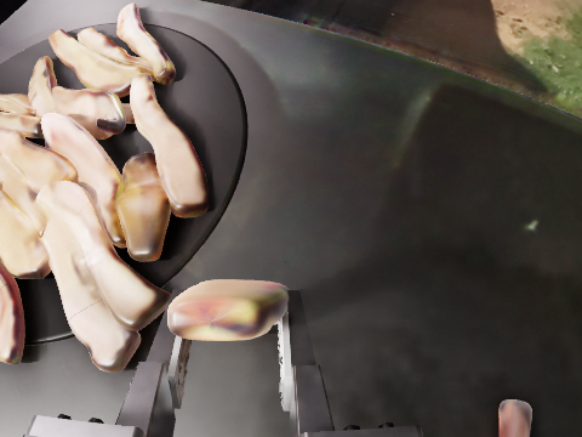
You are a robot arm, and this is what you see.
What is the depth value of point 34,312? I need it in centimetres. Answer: about 27.2 centimetres
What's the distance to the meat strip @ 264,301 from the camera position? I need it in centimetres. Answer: about 13.2 centimetres
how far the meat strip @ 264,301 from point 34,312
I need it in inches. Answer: about 8.4 inches
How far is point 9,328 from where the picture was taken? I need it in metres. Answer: about 0.247 metres
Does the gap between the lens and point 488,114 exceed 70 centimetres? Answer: no
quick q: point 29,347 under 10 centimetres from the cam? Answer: no
